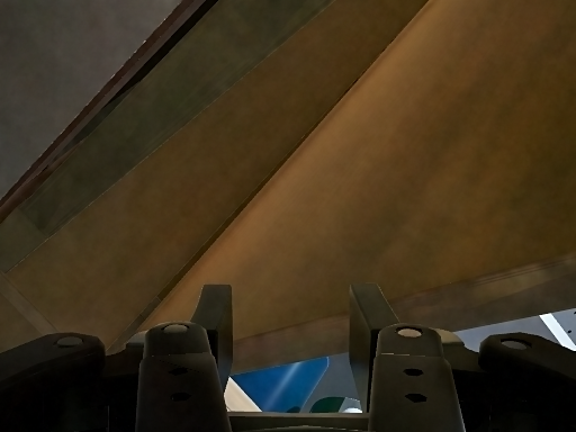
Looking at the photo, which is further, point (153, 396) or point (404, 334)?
point (404, 334)

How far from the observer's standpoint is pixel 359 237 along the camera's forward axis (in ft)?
0.912

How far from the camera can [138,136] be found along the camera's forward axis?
0.743 feet

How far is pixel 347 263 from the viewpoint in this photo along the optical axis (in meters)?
0.264

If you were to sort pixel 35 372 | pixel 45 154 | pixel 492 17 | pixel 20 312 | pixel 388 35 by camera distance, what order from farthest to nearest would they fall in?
1. pixel 388 35
2. pixel 492 17
3. pixel 20 312
4. pixel 45 154
5. pixel 35 372

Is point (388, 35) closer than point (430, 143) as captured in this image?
No

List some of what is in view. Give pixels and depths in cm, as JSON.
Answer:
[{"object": "panel", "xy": [153, 116], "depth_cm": 21.6}]

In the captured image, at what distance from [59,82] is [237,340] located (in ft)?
0.399

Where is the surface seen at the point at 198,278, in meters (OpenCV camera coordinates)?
(-0.054, 0.038, 0.411)

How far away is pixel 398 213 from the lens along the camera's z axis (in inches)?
10.64

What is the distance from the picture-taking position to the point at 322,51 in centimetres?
57.4

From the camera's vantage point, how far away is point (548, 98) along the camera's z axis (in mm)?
261

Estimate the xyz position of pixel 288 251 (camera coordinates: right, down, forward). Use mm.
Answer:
(0, 17, 330)

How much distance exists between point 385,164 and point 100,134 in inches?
5.99

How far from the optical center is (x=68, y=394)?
0.119m

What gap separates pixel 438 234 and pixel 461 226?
1.0 cm

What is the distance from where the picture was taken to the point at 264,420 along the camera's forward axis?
96 millimetres

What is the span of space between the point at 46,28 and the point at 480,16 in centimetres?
34.1
